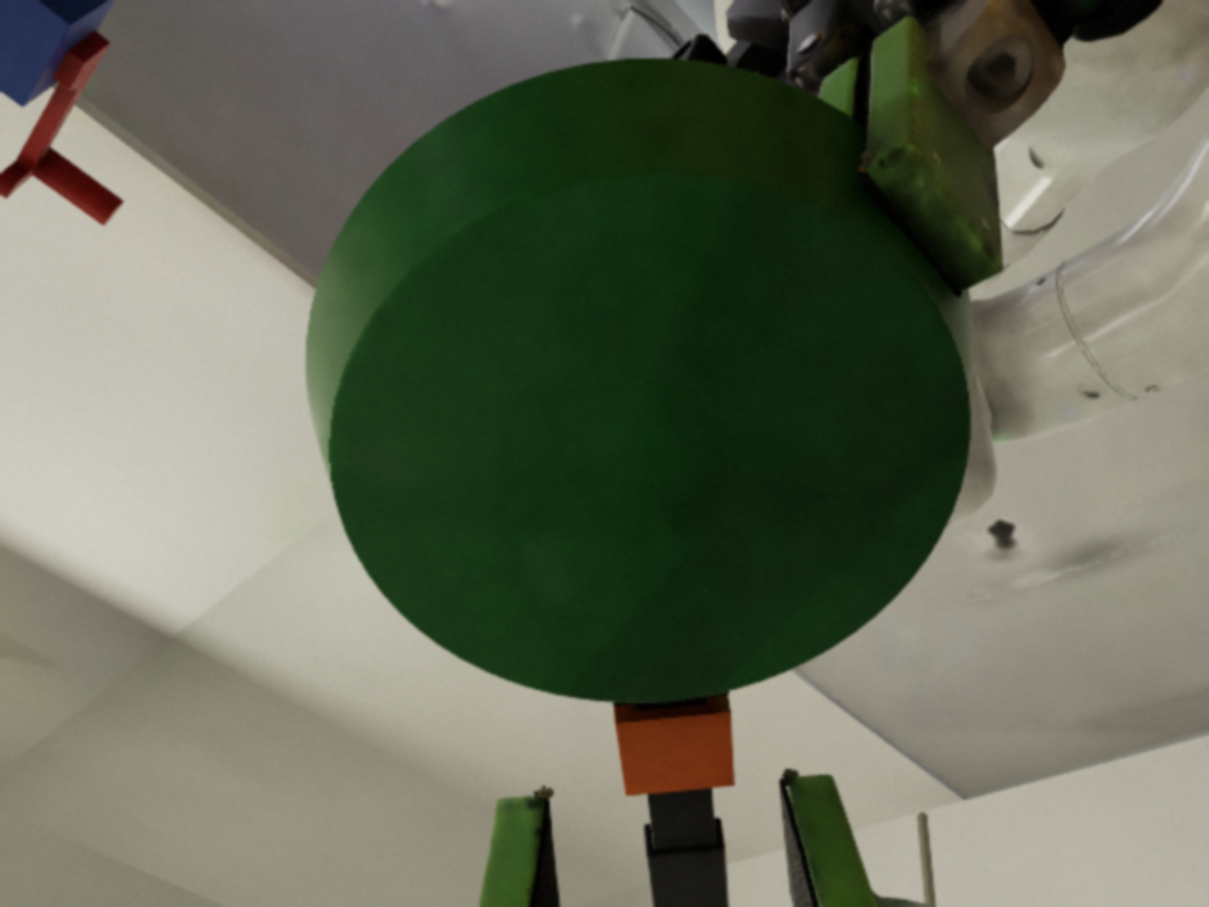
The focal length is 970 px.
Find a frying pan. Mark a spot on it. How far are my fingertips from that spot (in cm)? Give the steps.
Where the fingertips would meet: pixel (671, 842), depth ≈ 15.7 cm
Frying pan: pixel (647, 477), depth ≈ 13.5 cm
Ahead = object depth − fingertip depth = 13.5 − 15.7 = -2.2 cm
Right of the fingertips ≈ -0.5 cm
Down from the fingertips ≈ -5.9 cm
Straight-line distance = √(ahead² + right² + down²) = √((-2.2)² + (-0.5)² + (-5.9)²) = 6.3 cm
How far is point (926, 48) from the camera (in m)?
0.135
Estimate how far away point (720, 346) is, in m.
0.124
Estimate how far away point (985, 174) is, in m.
0.134
